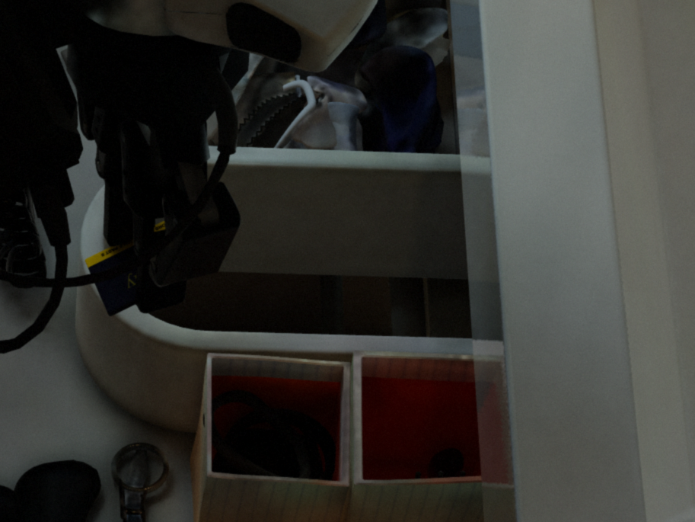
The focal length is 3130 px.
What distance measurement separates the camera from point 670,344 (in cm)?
137.3

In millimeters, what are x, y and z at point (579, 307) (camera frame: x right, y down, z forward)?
(93, 19, 1250)

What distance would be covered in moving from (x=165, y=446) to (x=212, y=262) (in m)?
0.219

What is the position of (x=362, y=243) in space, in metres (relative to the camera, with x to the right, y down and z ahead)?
(0.008, -0.009, 1.571)

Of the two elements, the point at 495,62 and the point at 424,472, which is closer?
the point at 495,62

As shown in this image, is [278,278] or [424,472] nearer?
[424,472]

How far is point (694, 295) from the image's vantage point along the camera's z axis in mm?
1413

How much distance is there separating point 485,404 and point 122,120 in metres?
0.192

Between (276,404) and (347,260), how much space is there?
13.9 cm

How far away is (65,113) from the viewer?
118.3 cm

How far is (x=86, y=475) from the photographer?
1474 mm

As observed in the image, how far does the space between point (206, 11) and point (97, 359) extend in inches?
13.38

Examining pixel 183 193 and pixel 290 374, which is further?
pixel 290 374

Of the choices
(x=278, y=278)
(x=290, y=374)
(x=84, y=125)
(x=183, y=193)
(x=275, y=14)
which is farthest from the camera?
(x=278, y=278)

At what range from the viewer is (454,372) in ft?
4.738

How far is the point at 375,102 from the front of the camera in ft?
5.249

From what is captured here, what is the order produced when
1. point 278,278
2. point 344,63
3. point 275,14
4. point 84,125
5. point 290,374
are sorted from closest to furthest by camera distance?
point 275,14
point 84,125
point 290,374
point 344,63
point 278,278

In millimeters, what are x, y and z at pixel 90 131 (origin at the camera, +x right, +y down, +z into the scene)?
(-111, -56, 1356)

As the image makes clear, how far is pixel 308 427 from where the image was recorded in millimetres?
1461

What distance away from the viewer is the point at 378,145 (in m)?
1.582

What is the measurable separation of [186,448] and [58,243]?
0.361 m

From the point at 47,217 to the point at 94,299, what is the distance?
0.314 m

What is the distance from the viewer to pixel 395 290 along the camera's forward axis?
1632 millimetres
